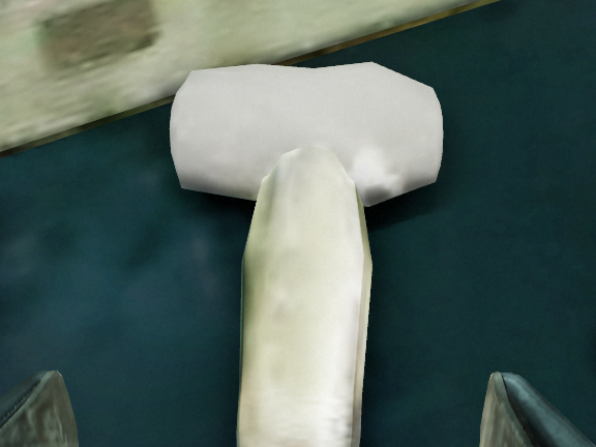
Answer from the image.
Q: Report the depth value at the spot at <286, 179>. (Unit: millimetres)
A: It's about 147 millimetres away.
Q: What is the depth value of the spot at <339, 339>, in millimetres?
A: The spot at <339, 339> sits about 137 millimetres away.
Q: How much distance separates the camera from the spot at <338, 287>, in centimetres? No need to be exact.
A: Around 14 centimetres.
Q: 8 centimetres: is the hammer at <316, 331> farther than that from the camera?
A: yes
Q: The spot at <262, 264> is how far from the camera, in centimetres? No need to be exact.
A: Looks like 14 centimetres.
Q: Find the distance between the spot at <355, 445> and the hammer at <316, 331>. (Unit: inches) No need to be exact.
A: approx 1 inch
